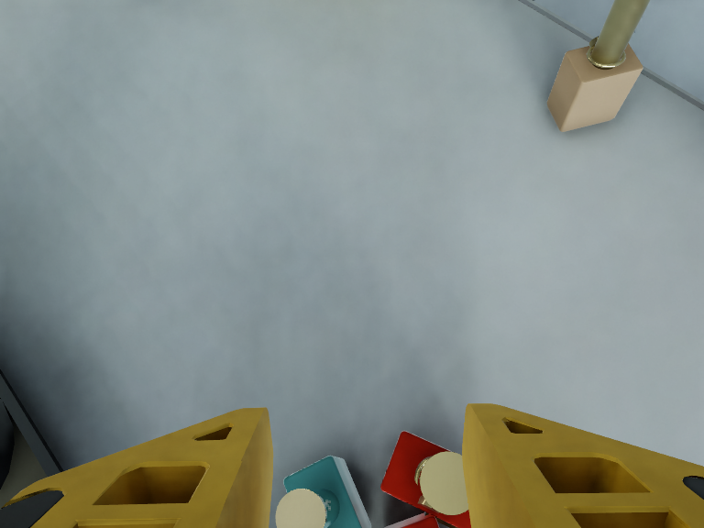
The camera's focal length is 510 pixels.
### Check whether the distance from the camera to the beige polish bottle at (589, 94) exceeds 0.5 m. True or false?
false

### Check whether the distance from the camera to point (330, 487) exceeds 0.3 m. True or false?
false

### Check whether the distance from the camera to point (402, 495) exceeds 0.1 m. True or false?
true

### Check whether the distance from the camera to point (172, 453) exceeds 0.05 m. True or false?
true

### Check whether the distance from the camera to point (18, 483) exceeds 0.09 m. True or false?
true

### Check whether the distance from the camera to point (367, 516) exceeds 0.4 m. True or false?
false

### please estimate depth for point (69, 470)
approx. 0.066 m

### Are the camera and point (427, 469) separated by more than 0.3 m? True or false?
false

